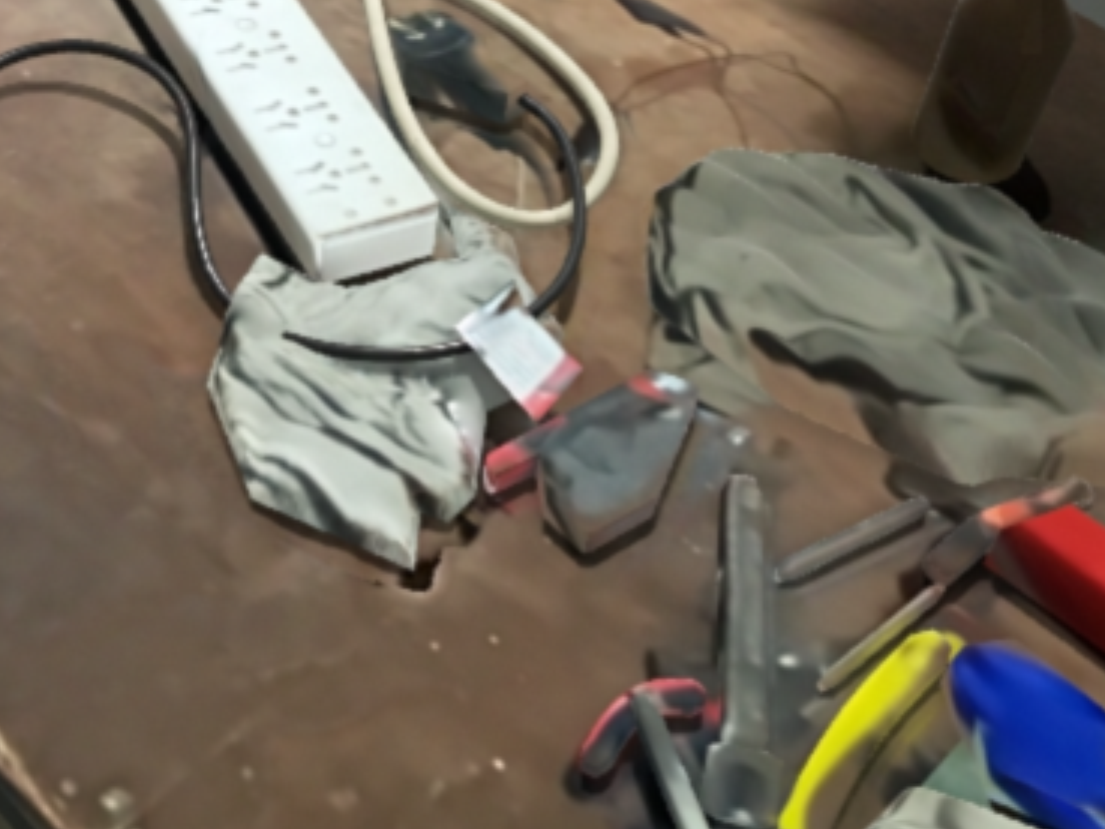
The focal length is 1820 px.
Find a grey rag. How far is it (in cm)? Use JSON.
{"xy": [307, 461], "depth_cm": 70.7}
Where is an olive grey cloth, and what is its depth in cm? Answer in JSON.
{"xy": [914, 283], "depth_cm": 80.2}
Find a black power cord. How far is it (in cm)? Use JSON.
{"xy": [457, 49], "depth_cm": 87.7}
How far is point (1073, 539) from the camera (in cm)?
71.6
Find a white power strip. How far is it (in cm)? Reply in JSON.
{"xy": [298, 157], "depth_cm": 80.3}
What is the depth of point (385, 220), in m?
0.784
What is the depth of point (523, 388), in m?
0.735
